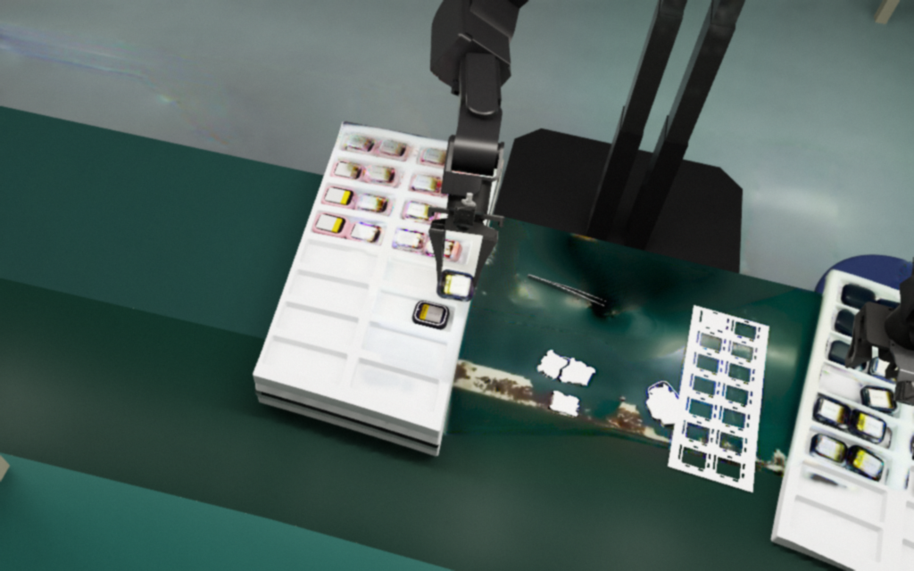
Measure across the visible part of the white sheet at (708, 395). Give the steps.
Real size: about 11.6 cm
Edge pixels: (680, 391), (760, 404)
Size in the image = sqrt((760 - 680)^2 + (404 - 391)^2) = 81 px
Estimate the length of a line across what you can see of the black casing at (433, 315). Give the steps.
Real size: about 5.0 cm
Edge pixels: (414, 310), (448, 319)
Size in the image = sqrt((448 - 414)^2 + (319 - 310)^2) = 35 px
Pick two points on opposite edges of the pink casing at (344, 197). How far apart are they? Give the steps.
Real size: about 5.3 cm
Edge pixels: (323, 193), (357, 200)
Size in the image = sqrt((357 - 323)^2 + (200 - 193)^2) = 35 px
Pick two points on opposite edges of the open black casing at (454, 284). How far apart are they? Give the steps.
Real size: about 5.2 cm
Edge pixels: (437, 282), (474, 288)
Size in the image = sqrt((474 - 437)^2 + (288 - 282)^2) = 37 px
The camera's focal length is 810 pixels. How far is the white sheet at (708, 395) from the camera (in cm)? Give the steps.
Depth = focal length * real size / size in the image = 810 * 11.6 / 81 = 116.0 cm
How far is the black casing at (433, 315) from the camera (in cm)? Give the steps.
Depth = focal length * real size / size in the image = 810 * 5.0 / 35 = 115.7 cm
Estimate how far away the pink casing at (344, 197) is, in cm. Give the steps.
Depth = focal length * real size / size in the image = 810 * 5.3 / 35 = 122.7 cm
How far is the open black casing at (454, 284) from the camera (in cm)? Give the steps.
Depth = focal length * real size / size in the image = 810 * 5.2 / 37 = 113.8 cm
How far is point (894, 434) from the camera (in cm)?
114.2
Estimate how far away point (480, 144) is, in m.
1.071
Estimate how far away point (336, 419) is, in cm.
108.9
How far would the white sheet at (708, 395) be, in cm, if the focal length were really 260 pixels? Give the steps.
Depth = focal length * real size / size in the image = 260 * 11.6 / 81 = 37.2 cm
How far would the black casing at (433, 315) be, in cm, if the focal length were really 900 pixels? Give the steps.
Depth = focal length * real size / size in the image = 900 * 5.0 / 35 = 128.6 cm
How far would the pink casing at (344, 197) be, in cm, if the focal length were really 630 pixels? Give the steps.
Depth = focal length * real size / size in the image = 630 * 5.3 / 35 = 95.4 cm
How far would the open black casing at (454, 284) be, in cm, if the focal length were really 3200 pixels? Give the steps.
Depth = focal length * real size / size in the image = 3200 * 5.2 / 37 = 449.7 cm
